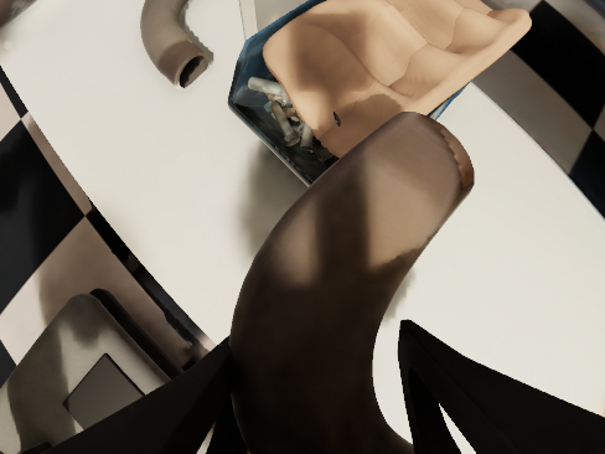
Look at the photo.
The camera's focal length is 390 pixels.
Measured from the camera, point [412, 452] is 9.6 cm away.
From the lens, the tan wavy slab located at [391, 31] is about 20.0 cm away.
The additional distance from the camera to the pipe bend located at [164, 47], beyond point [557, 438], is 21.0 cm.
